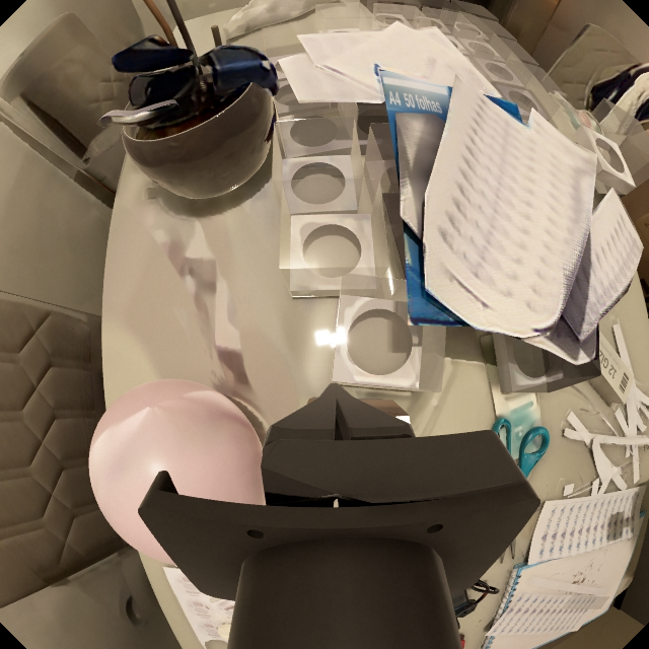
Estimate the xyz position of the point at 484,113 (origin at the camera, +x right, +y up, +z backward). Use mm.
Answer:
(196, 259, -272)

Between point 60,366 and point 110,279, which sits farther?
point 60,366

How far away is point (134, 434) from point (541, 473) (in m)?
0.46

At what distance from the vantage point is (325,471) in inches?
2.80

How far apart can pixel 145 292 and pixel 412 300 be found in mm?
327

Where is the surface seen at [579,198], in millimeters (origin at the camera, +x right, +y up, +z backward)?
(289, 143, -237)

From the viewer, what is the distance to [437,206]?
22.9cm

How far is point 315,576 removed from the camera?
4.6cm

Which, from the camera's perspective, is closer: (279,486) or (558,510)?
(279,486)

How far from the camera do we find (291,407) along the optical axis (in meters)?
0.32

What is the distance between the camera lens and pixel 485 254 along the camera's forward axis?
0.771 ft

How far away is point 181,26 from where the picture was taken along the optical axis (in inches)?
7.03

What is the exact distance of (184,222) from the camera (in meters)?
0.37

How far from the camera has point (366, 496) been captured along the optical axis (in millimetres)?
63

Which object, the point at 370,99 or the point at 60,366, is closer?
the point at 370,99

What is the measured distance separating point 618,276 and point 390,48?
44.3 centimetres

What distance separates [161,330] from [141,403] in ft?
0.58
